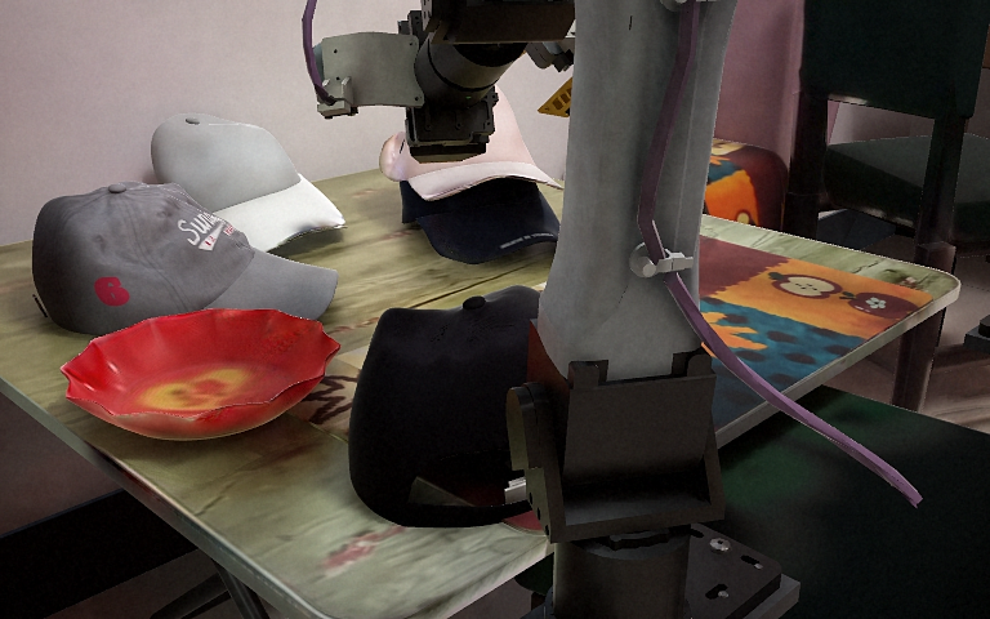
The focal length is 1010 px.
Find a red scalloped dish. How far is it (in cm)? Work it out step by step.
Location: (112, 377)
Opposite edges: (65, 396), (336, 353)
Apparent size = √((336 - 65)² + (396 - 353)²) = 274 px
Actual size ≈ 19.3 cm
Depth = focal length × actual size / apparent size = 1010 × 19.3 / 274 = 71.1 cm
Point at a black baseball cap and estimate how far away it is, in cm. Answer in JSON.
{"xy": [423, 402], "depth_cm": 59.9}
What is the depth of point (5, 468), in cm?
119.4
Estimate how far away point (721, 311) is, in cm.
94.0
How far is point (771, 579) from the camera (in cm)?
51.7
